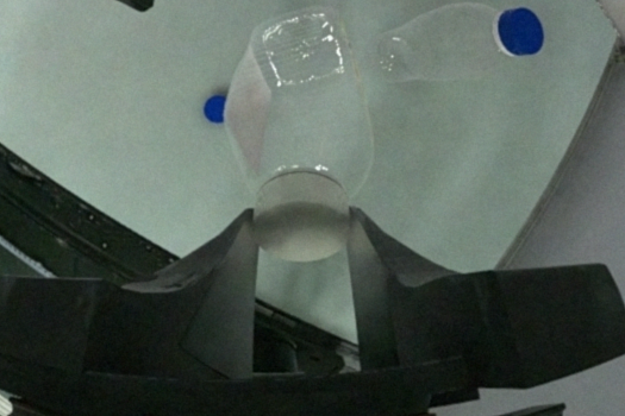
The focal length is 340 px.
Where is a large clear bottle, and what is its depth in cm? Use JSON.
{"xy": [304, 75], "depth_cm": 15.4}
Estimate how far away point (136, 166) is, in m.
0.339
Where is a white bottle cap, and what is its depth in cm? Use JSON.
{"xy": [287, 206], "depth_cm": 12.8}
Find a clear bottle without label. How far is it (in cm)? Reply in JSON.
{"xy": [442, 52], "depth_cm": 20.5}
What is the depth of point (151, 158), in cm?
33.9
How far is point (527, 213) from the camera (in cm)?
43.7
